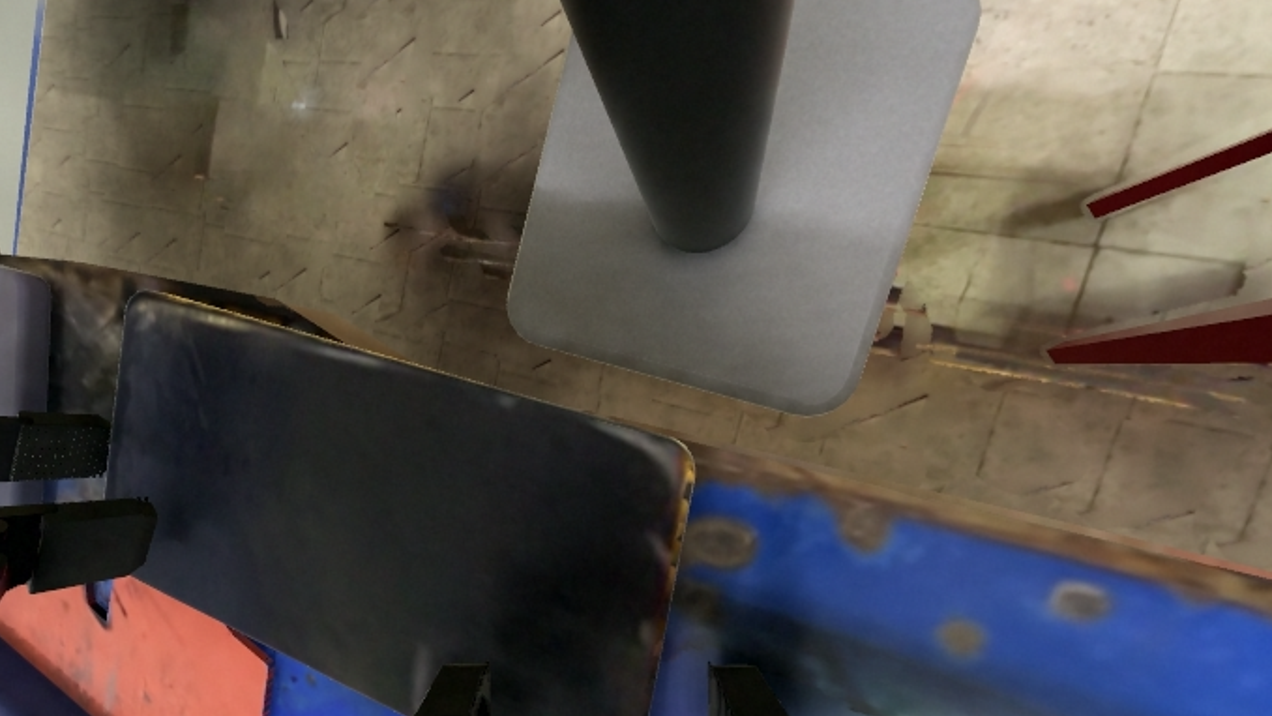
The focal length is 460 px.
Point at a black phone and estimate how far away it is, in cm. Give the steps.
Location: (244, 448)
Endpoints: (341, 683), (431, 369)
Span in pixels = √((431 - 341)² + (683 - 369)²) = 327 px
Actual span ≈ 7.8 cm
Distance from the camera = focal length × actual span / span in pixels = 460 × 7.8 / 327 = 11.0 cm
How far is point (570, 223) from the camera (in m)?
0.627
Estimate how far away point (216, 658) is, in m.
0.131
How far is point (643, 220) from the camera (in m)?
0.598
